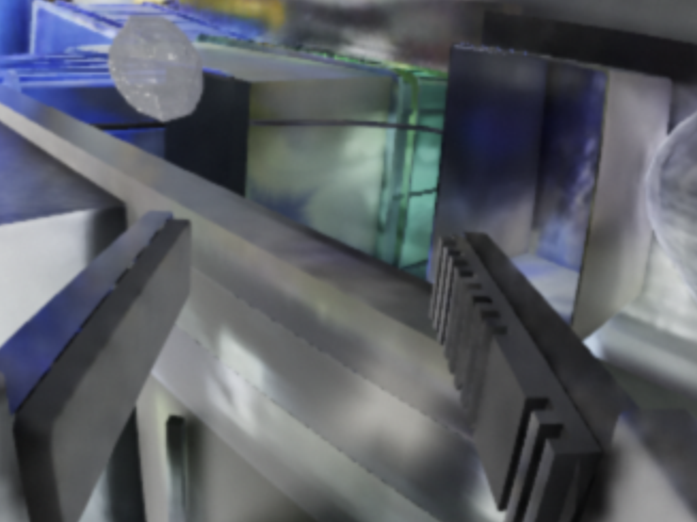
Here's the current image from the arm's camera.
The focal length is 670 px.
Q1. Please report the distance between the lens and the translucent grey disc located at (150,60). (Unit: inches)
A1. 16.2 in

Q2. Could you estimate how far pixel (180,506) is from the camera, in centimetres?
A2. 24.3 cm

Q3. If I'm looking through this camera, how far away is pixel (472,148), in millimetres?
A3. 701 mm

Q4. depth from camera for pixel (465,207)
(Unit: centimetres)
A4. 72.7 cm

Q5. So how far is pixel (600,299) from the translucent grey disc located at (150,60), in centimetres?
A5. 47.0 cm

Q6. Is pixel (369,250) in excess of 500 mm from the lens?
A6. yes

